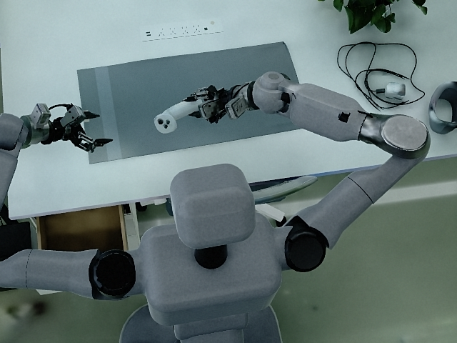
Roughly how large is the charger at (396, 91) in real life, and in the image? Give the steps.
Real span ≈ 6.6 cm
Endpoints: (385, 91), (405, 91)
Span in the image = 405 − 385 = 20 px
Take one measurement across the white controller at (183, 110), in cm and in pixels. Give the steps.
Real span ≈ 14.8 cm
Endpoints: (156, 128), (201, 100)
Span in the image = √((201 − 156)² + (128 − 100)²) = 53 px
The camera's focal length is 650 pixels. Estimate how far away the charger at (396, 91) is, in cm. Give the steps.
Distance = focal length × real span ÷ span in the image = 650 × 6.6 ÷ 20 = 214.5 cm
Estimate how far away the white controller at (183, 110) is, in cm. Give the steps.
Distance = focal length × real span ÷ span in the image = 650 × 14.8 ÷ 53 = 181.5 cm
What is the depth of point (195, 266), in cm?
141.9
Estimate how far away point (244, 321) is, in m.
1.705
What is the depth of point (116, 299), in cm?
147.6
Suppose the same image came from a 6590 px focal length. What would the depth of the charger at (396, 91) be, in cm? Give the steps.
Distance = focal length × real span ÷ span in the image = 6590 × 6.6 ÷ 20 = 2174.7 cm
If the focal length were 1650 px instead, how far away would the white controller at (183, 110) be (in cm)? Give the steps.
Distance = focal length × real span ÷ span in the image = 1650 × 14.8 ÷ 53 = 460.8 cm
